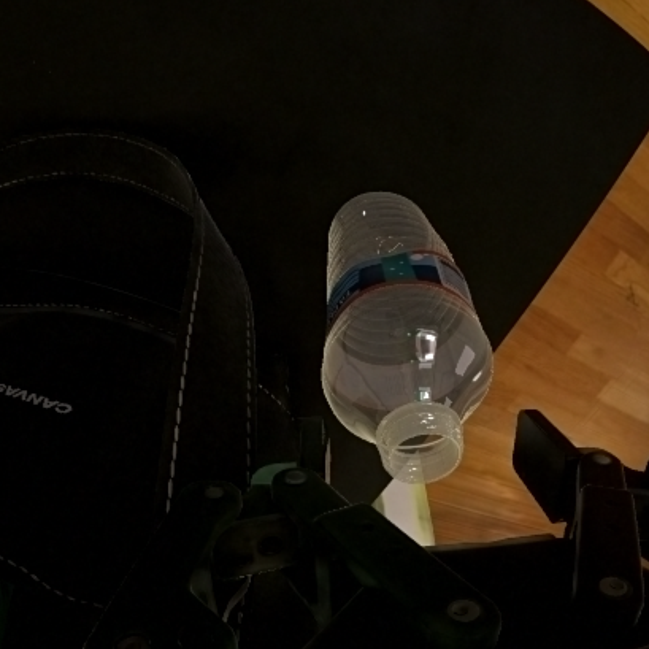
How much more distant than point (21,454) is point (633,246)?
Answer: 59.7cm
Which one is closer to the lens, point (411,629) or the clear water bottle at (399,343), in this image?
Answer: Point (411,629)
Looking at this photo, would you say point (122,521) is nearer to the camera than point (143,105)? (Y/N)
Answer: Y
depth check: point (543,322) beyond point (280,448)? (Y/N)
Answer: Y
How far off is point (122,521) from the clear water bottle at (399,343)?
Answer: 14.2cm
